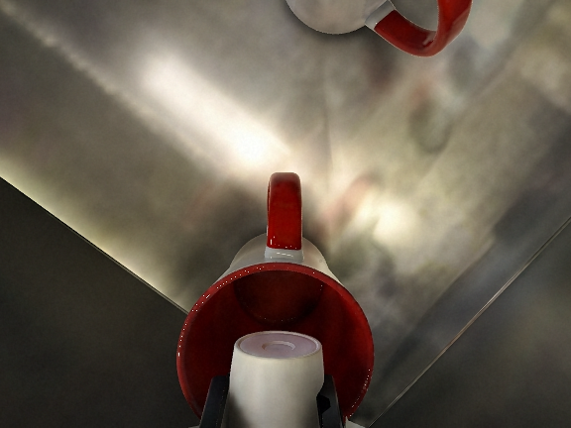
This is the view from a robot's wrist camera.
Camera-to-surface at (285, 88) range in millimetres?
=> About 254mm.
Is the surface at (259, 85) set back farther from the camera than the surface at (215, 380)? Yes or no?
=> Yes.
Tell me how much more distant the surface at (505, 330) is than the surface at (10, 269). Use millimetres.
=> About 49mm.
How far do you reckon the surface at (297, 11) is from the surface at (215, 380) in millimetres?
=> About 218mm.
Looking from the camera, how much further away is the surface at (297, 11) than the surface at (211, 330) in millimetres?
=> About 33mm.
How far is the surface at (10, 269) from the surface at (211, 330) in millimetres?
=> About 114mm.
